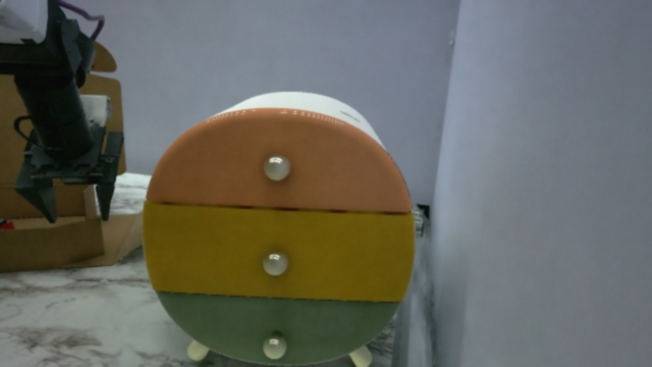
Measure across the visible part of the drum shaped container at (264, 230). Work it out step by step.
Physical span ≈ 22.7 cm
Edge pixels: (141, 225), (414, 231)
Apparent span = √((414 − 141)² + (231 − 225)²) = 273 px
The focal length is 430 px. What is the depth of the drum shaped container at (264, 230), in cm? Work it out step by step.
Distance = focal length × physical span ÷ apparent span = 430 × 22.7 ÷ 273 = 35.8 cm
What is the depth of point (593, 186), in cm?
13.4
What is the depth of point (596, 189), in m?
0.131
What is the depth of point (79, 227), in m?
0.581
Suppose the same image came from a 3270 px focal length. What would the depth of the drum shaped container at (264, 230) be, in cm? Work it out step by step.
Distance = focal length × physical span ÷ apparent span = 3270 × 22.7 ÷ 273 = 271.9 cm
